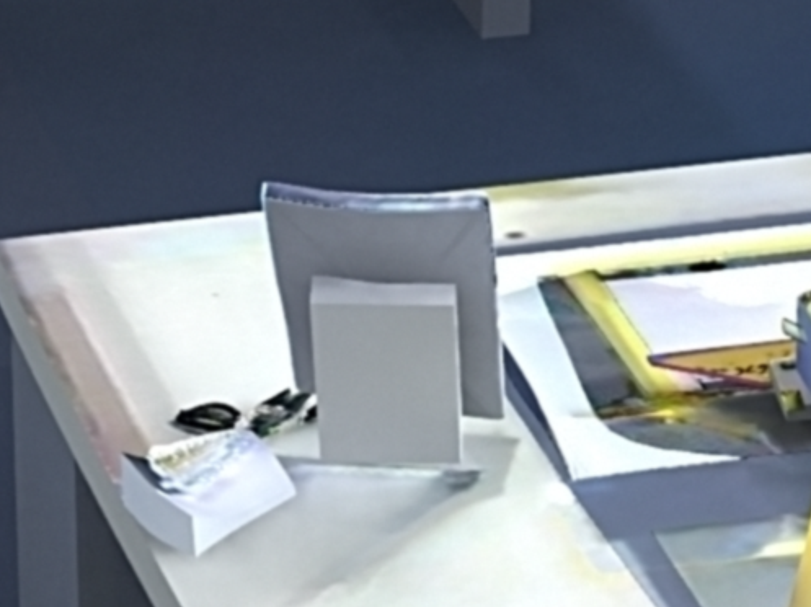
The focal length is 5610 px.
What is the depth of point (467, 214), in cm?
385.1
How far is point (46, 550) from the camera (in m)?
4.62
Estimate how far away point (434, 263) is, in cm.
388.7
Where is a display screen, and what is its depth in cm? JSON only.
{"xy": [369, 260], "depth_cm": 388.5}
